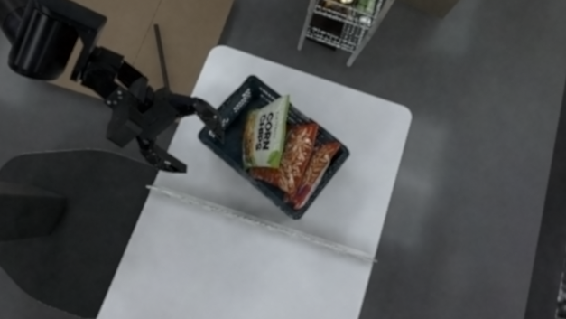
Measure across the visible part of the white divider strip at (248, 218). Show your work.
True size ≈ 59.7 cm
Edges: (147, 186), (377, 260)
Apparent size = sqrt((377 - 147)^2 + (260 - 186)^2) = 242 px
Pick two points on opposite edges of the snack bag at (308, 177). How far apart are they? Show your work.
True size ≈ 15.6 cm
Edges: (293, 203), (329, 143)
Apparent size = sqrt((329 - 293)^2 + (203 - 143)^2) = 70 px
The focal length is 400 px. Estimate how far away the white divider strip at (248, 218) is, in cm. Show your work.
Distance from the camera = focal length * true size / apparent size = 400 * 59.7 / 242 = 98.7 cm
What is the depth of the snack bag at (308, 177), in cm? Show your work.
Distance from the camera = focal length * true size / apparent size = 400 * 15.6 / 70 = 89.1 cm
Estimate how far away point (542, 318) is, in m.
1.68
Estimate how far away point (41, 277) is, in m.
1.41
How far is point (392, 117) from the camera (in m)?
1.10
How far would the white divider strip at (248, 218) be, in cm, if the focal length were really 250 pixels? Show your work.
Distance from the camera = focal length * true size / apparent size = 250 * 59.7 / 242 = 61.7 cm
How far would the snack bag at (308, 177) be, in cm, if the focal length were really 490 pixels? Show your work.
Distance from the camera = focal length * true size / apparent size = 490 * 15.6 / 70 = 109.2 cm
